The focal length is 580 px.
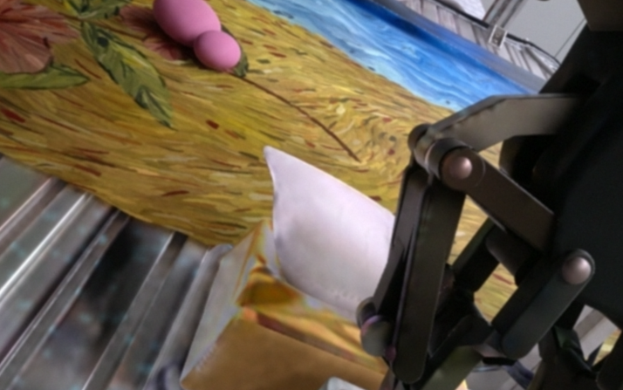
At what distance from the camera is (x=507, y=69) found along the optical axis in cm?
104.6

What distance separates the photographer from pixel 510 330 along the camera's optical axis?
0.483ft

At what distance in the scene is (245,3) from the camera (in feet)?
2.33

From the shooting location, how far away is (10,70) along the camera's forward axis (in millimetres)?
406

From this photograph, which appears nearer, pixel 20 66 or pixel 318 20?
pixel 20 66

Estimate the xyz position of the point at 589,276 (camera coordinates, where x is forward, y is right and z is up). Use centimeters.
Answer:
(14.4, 6.9, -2.0)

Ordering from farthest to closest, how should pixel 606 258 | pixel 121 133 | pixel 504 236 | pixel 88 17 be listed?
1. pixel 88 17
2. pixel 121 133
3. pixel 504 236
4. pixel 606 258

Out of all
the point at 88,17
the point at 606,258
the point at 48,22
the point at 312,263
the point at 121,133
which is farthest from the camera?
the point at 88,17

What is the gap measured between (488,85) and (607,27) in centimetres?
78.9

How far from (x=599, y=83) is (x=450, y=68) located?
2.481 ft

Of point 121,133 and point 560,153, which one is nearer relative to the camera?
point 560,153

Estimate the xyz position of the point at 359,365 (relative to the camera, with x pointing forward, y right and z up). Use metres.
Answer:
(0.238, 0.020, -0.070)

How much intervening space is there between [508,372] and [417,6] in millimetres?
901

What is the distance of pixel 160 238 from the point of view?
1.154ft

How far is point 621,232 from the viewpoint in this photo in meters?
0.14

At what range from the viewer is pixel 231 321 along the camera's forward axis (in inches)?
8.79

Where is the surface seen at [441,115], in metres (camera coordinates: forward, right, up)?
(0.718, 0.162, 0.099)

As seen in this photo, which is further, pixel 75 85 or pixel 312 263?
pixel 75 85

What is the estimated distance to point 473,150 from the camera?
0.14m

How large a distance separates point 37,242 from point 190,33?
281 millimetres

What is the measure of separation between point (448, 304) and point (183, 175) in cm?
26.4

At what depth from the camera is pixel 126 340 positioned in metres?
0.30

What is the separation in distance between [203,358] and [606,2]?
187mm
